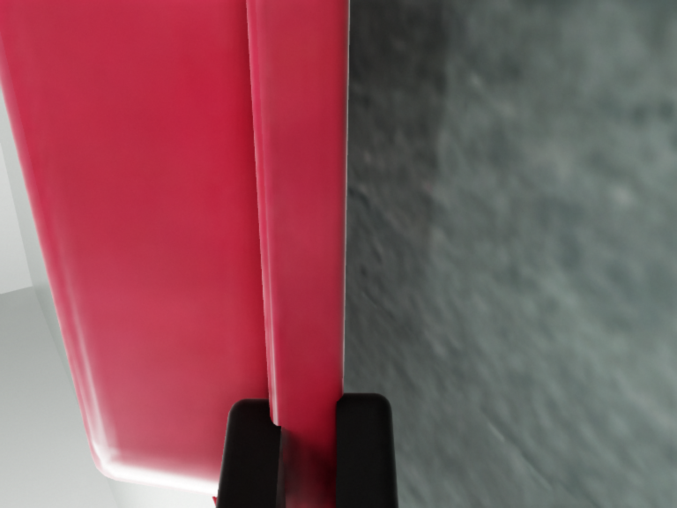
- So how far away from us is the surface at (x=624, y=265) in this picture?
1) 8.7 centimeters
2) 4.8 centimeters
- 1)
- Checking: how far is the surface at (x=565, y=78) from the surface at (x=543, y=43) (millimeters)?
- 5 millimeters.
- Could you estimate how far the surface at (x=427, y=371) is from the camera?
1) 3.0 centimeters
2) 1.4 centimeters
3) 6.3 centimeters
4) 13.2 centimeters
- 4)
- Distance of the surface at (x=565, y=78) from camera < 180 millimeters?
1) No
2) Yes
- 2)
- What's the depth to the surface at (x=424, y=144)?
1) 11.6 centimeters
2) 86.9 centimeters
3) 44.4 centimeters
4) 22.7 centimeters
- 1)
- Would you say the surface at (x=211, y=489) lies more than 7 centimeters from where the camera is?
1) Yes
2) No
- 1)
